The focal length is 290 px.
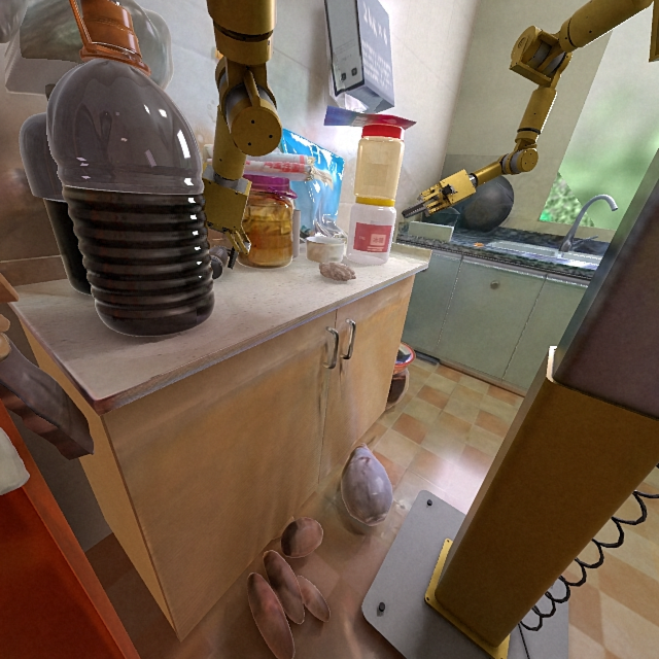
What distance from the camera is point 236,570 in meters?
0.728

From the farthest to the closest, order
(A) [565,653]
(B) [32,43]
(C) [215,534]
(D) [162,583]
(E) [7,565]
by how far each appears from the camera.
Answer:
(A) [565,653] > (C) [215,534] > (D) [162,583] > (B) [32,43] > (E) [7,565]

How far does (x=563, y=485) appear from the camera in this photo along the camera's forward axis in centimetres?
48.6

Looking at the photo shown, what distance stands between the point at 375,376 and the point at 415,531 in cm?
50.1

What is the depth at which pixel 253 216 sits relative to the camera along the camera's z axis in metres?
0.694

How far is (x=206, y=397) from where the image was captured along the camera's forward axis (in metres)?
0.462

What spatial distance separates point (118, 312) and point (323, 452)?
721 mm

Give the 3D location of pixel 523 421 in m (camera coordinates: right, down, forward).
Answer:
(0.334, 0.159, 0.506)

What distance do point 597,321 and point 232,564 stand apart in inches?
34.70

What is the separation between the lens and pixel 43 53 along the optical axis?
15.00 inches

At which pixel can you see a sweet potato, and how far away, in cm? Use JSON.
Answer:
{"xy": [322, 609], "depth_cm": 73.4}

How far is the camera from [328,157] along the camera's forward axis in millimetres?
1053

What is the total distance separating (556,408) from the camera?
1.498 feet

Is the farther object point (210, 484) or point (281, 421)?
point (281, 421)

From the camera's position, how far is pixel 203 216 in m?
0.405

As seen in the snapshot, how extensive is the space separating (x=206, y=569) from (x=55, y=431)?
0.506m

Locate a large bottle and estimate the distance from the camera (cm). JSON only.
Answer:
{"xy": [123, 217], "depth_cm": 33.2}

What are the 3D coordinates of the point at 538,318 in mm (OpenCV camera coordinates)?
(1061, -55, 1494)

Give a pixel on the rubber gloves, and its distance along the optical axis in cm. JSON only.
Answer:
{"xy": [36, 399], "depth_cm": 29.7}

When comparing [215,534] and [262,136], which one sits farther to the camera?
[215,534]
